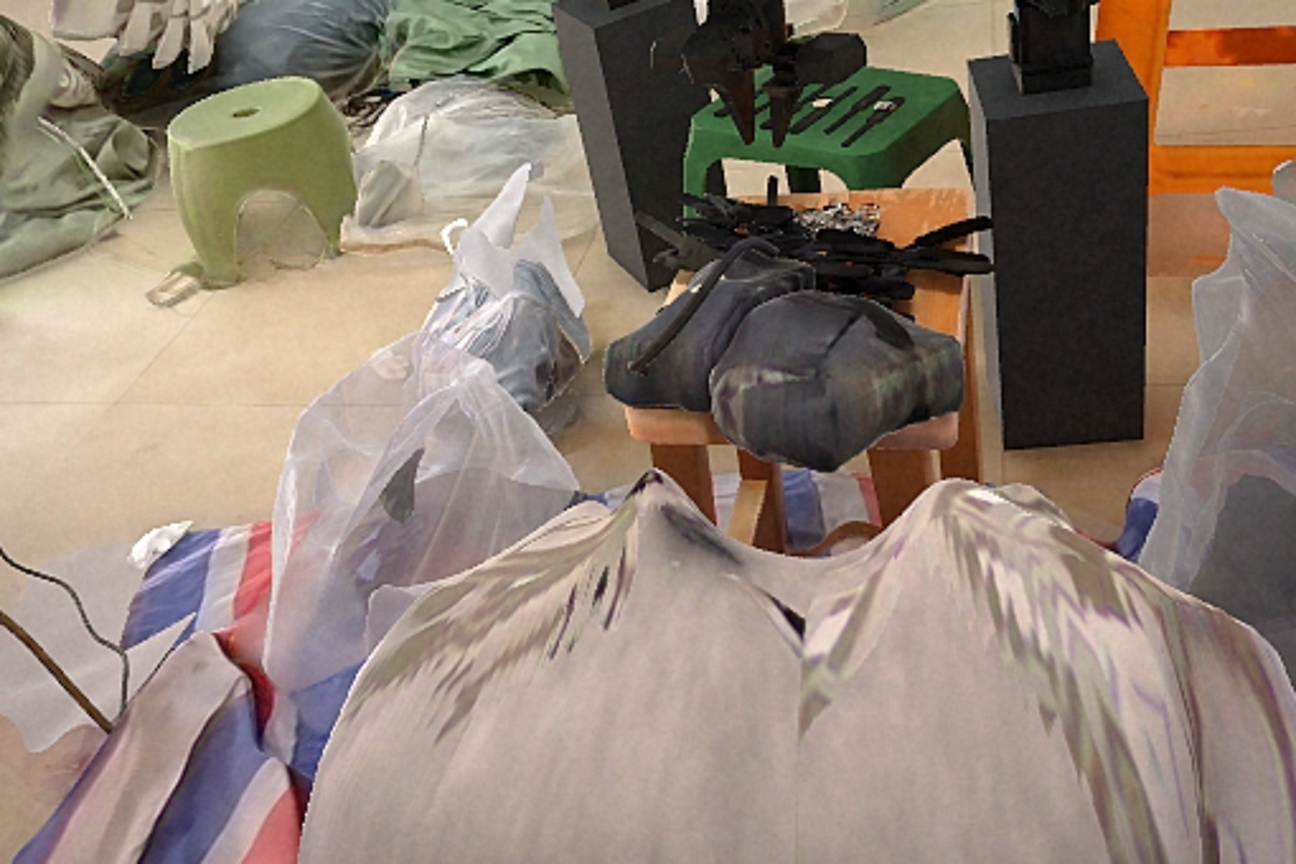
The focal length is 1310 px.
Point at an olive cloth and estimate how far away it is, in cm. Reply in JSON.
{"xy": [8, 118], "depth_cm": 235.7}
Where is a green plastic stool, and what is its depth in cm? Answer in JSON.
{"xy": [313, 141], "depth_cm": 203.6}
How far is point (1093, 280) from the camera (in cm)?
126.4
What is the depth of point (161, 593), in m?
1.469
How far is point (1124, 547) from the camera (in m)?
1.193
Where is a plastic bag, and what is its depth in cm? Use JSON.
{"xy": [517, 334], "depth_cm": 150.4}
